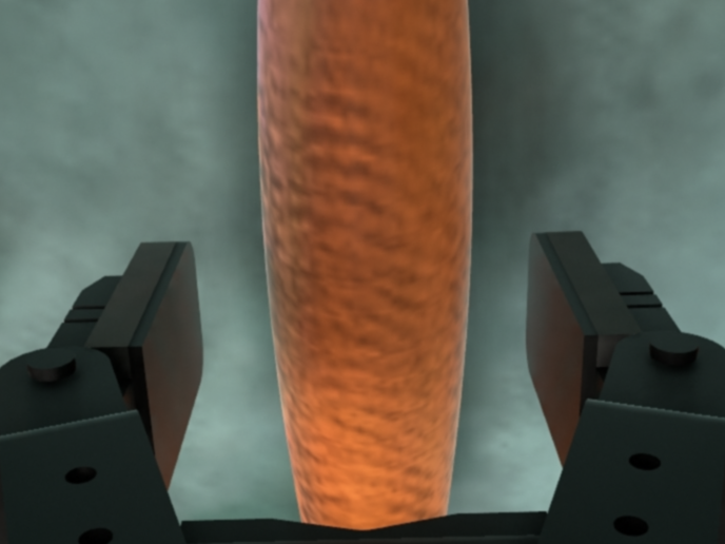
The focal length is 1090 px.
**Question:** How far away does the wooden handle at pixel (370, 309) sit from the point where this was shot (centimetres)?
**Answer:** 14.4 centimetres

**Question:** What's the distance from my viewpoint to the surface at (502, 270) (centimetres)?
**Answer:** 18.0 centimetres

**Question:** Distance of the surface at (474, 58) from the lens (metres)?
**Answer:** 0.155 metres

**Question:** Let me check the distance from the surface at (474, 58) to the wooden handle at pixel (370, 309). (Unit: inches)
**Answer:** 1.6 inches

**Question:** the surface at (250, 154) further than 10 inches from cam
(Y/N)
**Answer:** N

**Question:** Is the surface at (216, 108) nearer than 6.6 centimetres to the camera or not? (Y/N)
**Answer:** N

